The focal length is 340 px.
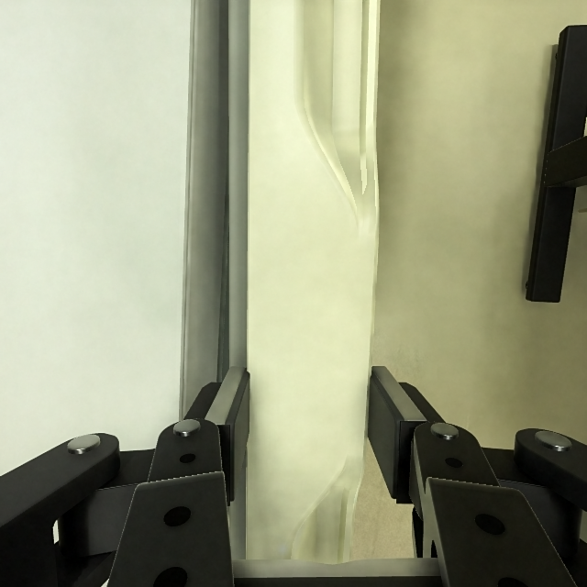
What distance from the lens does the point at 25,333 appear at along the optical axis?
11.9 centimetres

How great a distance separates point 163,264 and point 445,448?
0.301 feet

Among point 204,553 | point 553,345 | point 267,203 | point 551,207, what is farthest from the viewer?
point 553,345

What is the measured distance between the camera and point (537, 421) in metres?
0.931

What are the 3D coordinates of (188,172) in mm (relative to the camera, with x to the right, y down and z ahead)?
(-32, -37, 106)

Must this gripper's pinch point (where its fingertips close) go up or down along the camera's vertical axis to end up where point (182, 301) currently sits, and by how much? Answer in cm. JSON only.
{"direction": "up", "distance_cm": 3.2}

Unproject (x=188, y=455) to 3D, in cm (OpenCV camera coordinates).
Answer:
(-1.9, 3.0, 6.4)

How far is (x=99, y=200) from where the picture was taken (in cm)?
10.9

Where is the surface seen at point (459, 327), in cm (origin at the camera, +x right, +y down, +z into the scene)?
(44.6, 9.3, 92.3)

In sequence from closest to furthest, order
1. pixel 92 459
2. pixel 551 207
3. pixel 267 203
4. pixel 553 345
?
pixel 92 459 → pixel 267 203 → pixel 551 207 → pixel 553 345

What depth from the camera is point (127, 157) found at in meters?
0.106

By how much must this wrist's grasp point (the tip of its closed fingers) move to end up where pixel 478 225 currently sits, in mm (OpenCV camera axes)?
(471, -210, 763)

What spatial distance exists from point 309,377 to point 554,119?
986 mm

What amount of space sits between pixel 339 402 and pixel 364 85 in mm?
106

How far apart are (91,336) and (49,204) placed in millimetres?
45

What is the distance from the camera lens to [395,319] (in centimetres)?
94.1

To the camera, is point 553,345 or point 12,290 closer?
point 12,290

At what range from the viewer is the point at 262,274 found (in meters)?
0.105

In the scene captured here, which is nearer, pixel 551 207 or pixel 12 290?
pixel 12 290

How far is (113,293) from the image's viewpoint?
113 millimetres

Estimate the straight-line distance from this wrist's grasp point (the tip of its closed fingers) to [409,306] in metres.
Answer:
0.870

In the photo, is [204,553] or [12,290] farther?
[12,290]

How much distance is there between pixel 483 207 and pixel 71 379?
97.4 centimetres

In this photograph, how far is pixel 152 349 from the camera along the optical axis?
0.373ft

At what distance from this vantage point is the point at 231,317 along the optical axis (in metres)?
0.122

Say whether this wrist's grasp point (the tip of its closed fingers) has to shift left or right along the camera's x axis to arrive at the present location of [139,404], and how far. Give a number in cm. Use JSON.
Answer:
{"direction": "left", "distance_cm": 5.7}

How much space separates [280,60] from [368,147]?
0.123ft
